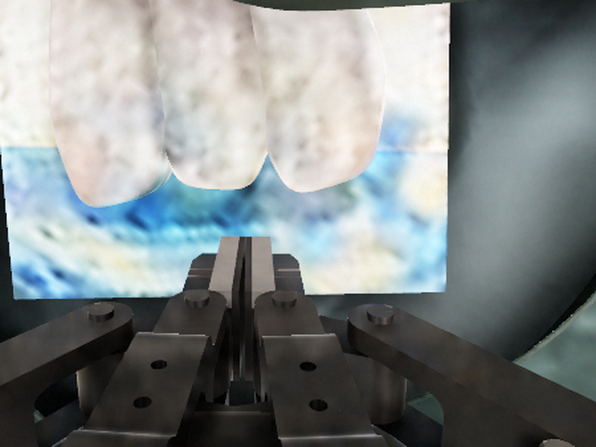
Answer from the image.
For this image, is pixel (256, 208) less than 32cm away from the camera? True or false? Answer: True.
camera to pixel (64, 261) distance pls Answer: 16.2cm.
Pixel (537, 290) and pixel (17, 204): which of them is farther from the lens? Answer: Pixel (537, 290).
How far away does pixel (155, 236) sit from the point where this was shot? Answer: 16.1cm.
